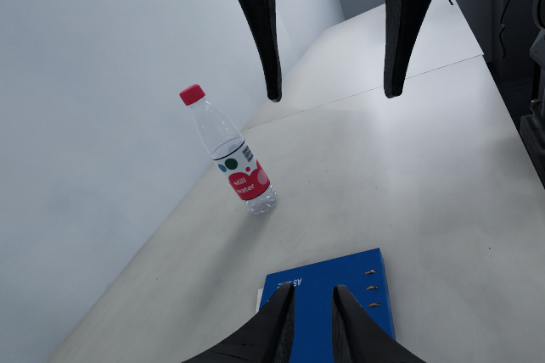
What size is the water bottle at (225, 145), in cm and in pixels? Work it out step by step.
Real size ~ 20.3 cm
Opposite edges: (196, 101), (268, 209)
Size in the image = sqrt((268 - 196)**2 + (209 - 101)**2) = 130 px
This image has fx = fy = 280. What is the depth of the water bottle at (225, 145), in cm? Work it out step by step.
Depth = focal length * real size / size in the image = 280 * 20.3 / 130 = 43.7 cm
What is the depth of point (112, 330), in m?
0.436
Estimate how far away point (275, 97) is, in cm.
16.5
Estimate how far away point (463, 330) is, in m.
0.241
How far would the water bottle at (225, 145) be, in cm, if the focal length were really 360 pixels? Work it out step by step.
Depth = focal length * real size / size in the image = 360 * 20.3 / 130 = 56.2 cm
